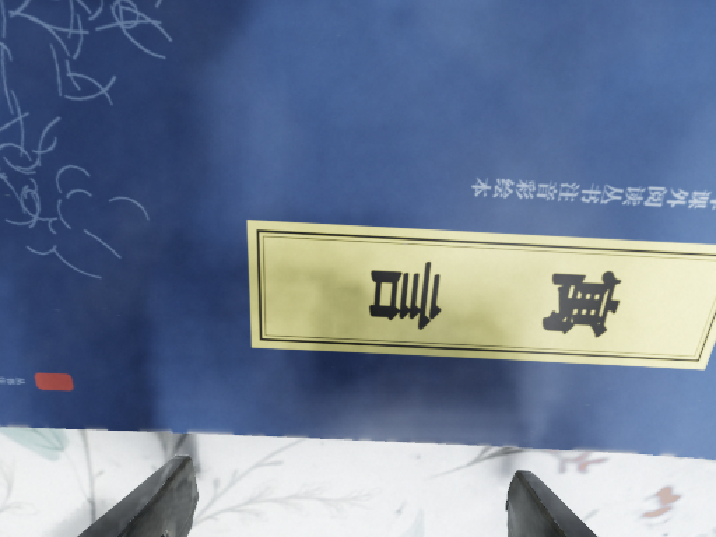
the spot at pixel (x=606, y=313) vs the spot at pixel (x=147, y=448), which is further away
the spot at pixel (x=147, y=448)
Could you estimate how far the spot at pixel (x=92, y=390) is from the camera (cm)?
7.6 cm
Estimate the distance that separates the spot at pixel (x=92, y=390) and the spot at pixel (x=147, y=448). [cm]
2.9 cm
